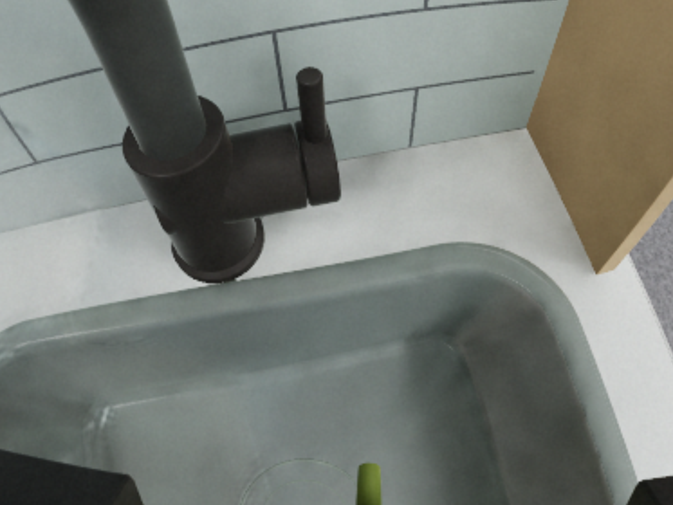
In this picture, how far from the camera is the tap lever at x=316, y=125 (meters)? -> I'd estimate 0.161 meters.
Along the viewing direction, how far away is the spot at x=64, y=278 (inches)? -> 8.2 inches from the camera.
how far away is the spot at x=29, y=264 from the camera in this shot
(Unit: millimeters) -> 211 millimeters.
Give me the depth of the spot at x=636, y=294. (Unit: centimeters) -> 19.5 centimeters.
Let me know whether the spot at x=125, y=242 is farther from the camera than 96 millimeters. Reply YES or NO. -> YES
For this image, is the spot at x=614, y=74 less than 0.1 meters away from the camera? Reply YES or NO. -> NO
